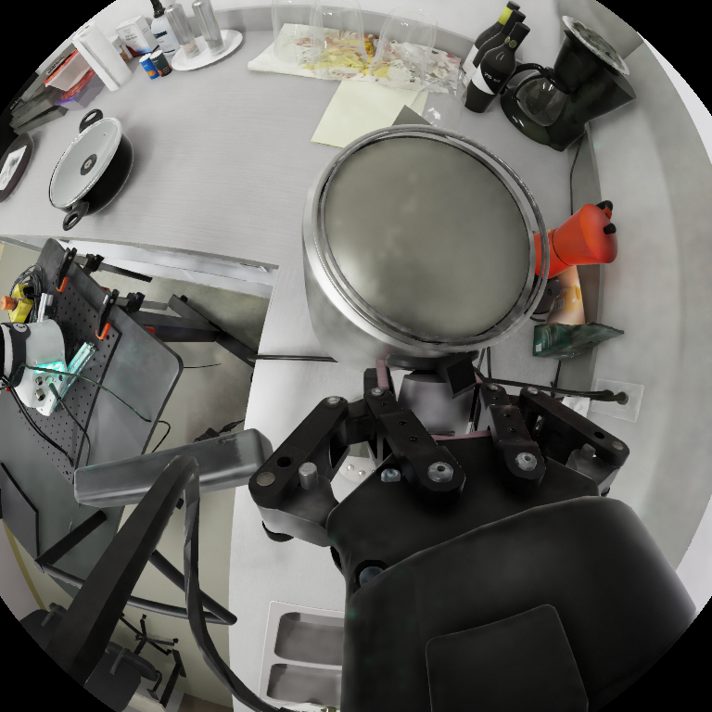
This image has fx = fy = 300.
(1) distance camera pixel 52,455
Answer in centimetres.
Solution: 44.7 centimeters
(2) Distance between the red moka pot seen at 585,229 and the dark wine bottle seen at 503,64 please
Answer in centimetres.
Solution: 42.0 centimeters
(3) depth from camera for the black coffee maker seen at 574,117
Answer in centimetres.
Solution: 41.3 centimeters
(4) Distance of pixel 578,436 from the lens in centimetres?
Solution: 8.6 centimeters
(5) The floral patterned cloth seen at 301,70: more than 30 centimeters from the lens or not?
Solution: yes
